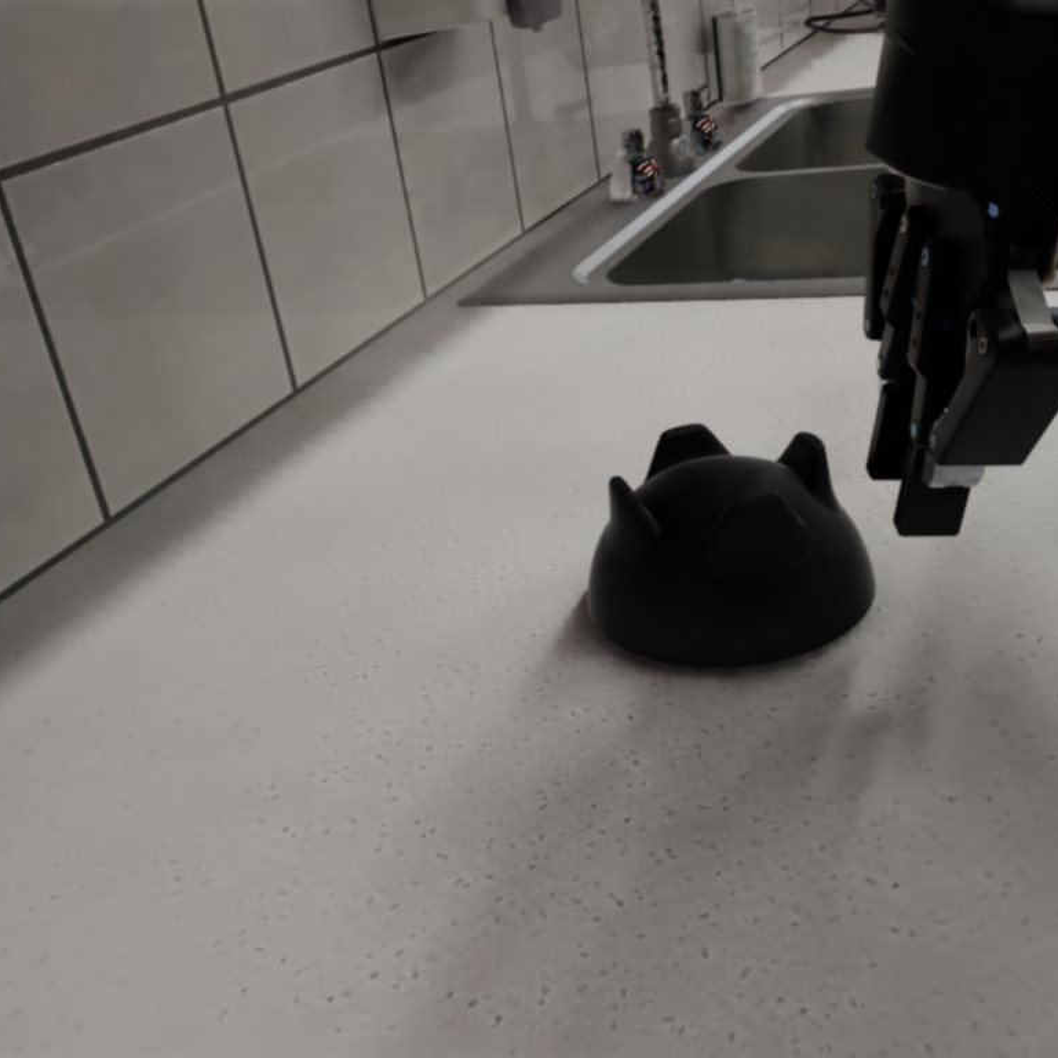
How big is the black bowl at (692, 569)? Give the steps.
Actual size ≈ 11.1 cm
Edges: (599, 537), (870, 559)
Size in the image = √((870 − 599)² + (559 − 537)²) = 272 px
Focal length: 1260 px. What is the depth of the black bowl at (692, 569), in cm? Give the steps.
Distance = focal length × actual size ÷ size in the image = 1260 × 11.1 ÷ 272 = 51.4 cm
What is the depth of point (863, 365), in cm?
76.5
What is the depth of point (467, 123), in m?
1.100
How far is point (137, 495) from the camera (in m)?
0.758
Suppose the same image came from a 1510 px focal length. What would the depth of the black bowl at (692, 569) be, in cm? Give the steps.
Distance = focal length × actual size ÷ size in the image = 1510 × 11.1 ÷ 272 = 61.6 cm
